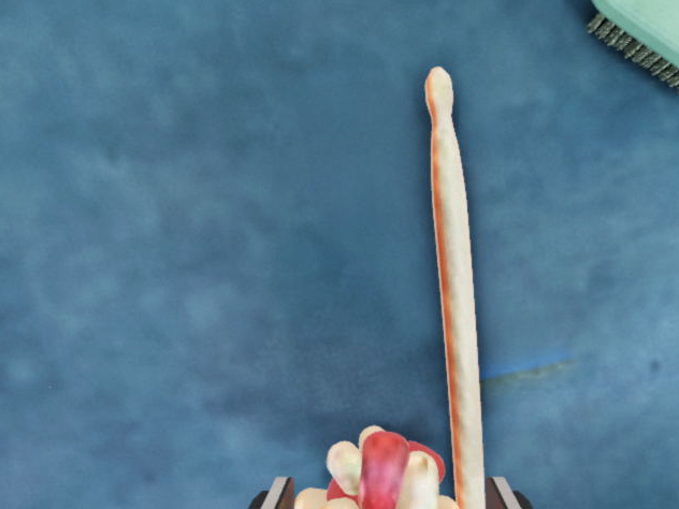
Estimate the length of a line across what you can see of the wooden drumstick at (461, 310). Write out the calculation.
Actual span ≈ 1.5 cm
Edge pixels: (442, 312), (474, 310)
Span in the image = sqrt((474 - 442)^2 + (312 - 310)^2) = 32 px
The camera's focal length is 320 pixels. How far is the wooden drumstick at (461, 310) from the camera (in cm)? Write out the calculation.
Distance from the camera = focal length * actual span / span in the image = 320 * 1.5 / 32 = 15.0 cm
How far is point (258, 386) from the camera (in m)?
0.17
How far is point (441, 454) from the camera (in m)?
0.18
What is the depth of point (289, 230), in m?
0.16
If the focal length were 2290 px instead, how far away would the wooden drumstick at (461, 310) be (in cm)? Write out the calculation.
Distance from the camera = focal length * actual span / span in the image = 2290 * 1.5 / 32 = 107.3 cm
